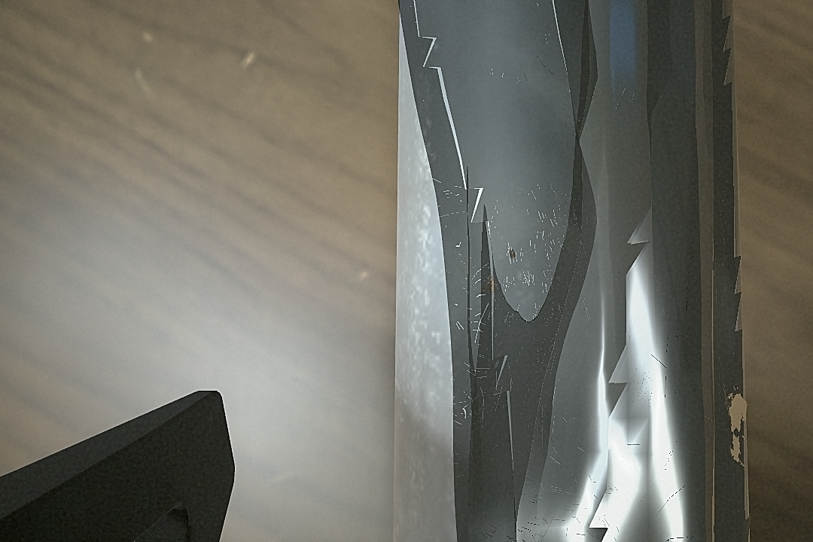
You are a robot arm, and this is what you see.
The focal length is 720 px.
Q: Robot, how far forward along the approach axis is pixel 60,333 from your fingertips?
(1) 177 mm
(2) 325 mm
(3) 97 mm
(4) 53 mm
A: (4)
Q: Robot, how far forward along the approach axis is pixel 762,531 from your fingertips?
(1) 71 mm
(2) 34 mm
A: (2)
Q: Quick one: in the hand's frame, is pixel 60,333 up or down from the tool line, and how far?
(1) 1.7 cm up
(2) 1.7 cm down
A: (2)
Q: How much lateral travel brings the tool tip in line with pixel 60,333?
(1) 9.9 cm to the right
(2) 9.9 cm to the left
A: (2)
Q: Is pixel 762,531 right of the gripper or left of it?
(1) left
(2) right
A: (2)
